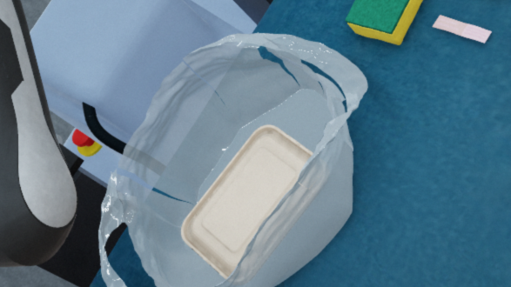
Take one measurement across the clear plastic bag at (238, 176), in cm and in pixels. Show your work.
Physical size ≈ 27.6 cm
Edge pixels: (118, 161), (352, 191)
Apparent size = sqrt((352 - 118)^2 + (191 - 161)^2) = 236 px
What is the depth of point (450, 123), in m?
1.17
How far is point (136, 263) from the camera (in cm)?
128.9
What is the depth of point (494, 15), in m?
1.21
